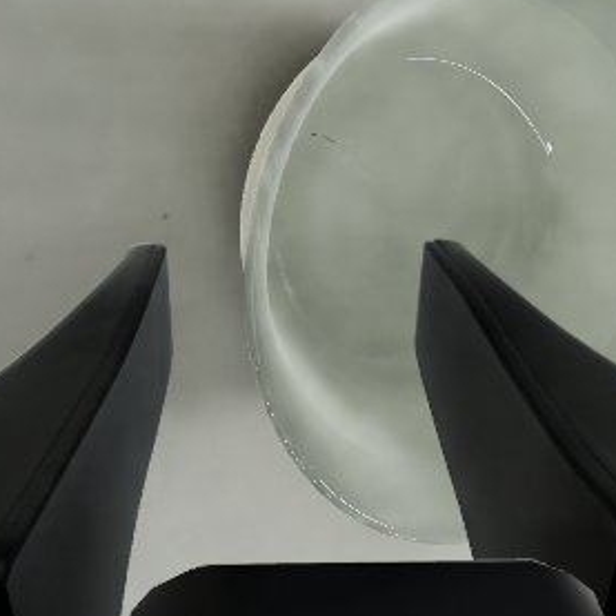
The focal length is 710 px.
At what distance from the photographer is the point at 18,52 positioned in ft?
0.454

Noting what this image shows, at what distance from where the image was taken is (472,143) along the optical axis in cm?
19.0

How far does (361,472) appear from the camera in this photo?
0.154 meters

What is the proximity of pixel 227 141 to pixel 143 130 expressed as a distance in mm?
21

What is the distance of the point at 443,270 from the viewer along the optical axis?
4.20 inches

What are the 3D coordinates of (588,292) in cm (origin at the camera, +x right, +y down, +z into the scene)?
(7.5, -0.6, 19.6)

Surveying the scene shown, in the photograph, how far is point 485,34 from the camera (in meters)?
0.167

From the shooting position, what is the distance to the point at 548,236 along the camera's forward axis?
0.202 meters

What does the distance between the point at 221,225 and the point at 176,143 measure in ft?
0.077

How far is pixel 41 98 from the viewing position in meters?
0.144

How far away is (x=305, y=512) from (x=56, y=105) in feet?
0.424

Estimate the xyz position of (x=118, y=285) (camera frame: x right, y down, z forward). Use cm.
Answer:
(-2.6, -0.4, 9.9)

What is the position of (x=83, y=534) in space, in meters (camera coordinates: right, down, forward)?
(-0.022, 0.021, 0.073)

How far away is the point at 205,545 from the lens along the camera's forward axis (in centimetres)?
20.0

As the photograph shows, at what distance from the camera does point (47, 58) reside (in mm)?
141
